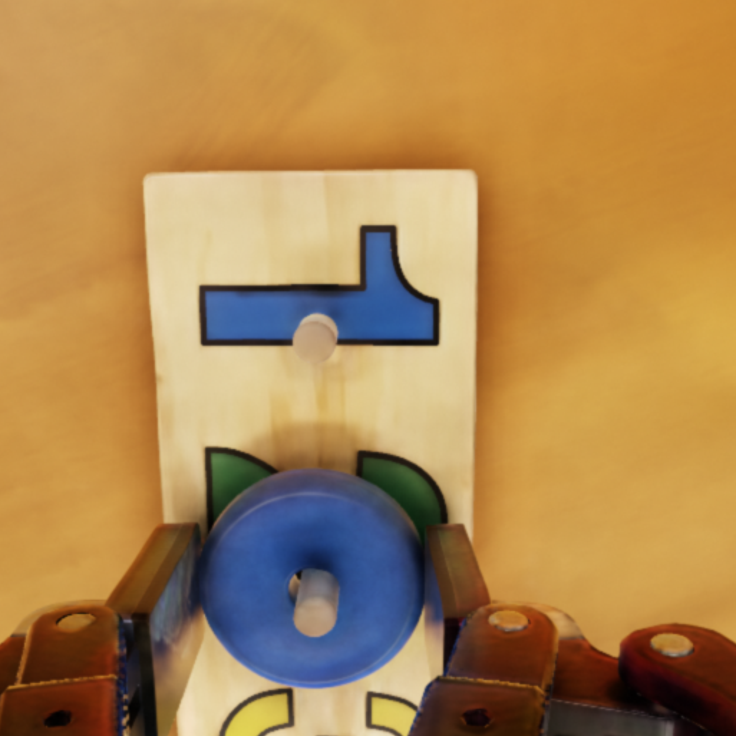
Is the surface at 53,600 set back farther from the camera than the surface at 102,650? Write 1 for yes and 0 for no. 1
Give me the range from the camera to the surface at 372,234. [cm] 15 centimetres
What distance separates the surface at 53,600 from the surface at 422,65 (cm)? 12 centimetres
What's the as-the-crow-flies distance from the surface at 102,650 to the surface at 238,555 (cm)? 5 centimetres
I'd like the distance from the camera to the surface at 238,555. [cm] 15 centimetres
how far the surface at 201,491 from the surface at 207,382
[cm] 2 centimetres
